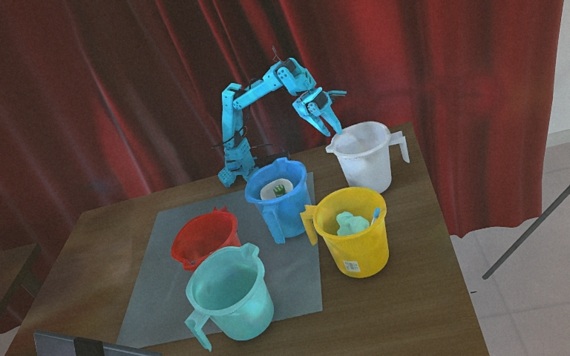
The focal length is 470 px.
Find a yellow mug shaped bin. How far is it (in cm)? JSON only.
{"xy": [359, 263], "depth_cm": 78.0}
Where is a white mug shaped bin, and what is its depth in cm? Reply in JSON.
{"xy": [359, 162], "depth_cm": 90.2}
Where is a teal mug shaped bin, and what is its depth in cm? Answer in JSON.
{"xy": [246, 305], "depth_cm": 71.7}
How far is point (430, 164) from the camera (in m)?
1.547
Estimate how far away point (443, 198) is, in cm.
163.3
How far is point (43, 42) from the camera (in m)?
1.304
